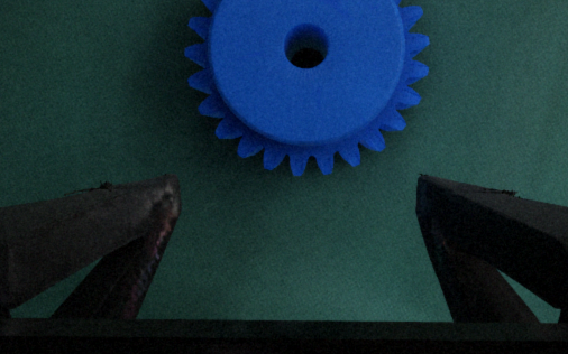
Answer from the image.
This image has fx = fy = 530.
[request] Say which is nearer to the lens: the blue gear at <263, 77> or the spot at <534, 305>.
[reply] The blue gear at <263, 77>, it seems.
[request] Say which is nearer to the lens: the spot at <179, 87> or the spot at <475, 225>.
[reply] The spot at <475, 225>, it seems.
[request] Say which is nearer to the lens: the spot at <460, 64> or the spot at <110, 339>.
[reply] The spot at <110, 339>, it seems.
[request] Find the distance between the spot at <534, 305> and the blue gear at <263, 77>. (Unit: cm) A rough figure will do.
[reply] Around 14 centimetres, point to point.
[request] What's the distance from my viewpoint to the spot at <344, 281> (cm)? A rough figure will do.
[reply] I'd estimate 21 centimetres.
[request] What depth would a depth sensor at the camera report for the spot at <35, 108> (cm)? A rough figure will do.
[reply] 21 centimetres from the camera.
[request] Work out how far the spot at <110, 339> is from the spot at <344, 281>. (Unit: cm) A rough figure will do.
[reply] Approximately 15 centimetres.
